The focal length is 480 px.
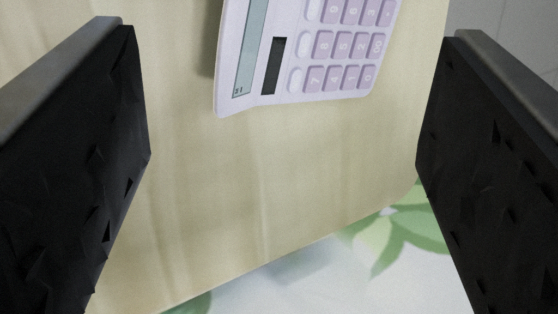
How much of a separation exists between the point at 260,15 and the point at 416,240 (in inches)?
11.50

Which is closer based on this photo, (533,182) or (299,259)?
(533,182)

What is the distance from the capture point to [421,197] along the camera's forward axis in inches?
19.31

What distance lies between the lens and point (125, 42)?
0.224ft

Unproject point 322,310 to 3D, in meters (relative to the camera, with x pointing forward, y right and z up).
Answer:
(0.394, 0.036, -0.126)

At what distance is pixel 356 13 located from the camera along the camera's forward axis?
288 mm

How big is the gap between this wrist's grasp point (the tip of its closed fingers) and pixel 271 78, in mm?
196

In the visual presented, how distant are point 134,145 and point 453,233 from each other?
0.05 metres

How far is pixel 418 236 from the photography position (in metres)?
0.45

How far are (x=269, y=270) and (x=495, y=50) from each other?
1.273 ft

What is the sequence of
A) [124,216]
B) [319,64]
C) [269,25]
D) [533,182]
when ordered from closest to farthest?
[533,182] < [124,216] < [269,25] < [319,64]

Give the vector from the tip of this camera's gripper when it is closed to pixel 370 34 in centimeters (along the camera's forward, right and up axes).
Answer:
(23.2, 5.8, 7.0)

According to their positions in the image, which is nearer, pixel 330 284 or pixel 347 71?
pixel 347 71

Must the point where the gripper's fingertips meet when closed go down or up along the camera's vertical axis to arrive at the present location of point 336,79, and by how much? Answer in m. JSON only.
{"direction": "up", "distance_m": 0.040}

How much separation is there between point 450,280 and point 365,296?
0.07m

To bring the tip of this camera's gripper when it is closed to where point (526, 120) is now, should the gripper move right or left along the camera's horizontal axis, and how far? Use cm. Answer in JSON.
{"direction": "right", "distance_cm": 2.5}

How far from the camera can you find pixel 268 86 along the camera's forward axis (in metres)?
0.27

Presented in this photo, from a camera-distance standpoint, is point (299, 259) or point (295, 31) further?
point (299, 259)

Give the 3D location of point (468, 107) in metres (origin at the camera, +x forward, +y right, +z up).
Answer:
(0.061, 0.024, 0.006)

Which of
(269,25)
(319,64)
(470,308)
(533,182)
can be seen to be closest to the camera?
(533,182)

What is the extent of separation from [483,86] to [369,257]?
39.6 centimetres

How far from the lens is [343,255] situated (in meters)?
0.44

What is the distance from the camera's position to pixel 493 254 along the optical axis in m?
0.05

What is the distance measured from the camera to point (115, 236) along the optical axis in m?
0.07

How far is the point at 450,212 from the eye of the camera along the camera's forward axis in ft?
0.22

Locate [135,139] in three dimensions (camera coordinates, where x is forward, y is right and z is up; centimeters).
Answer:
(7.4, -2.2, 0.3)

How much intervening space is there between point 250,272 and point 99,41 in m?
0.39
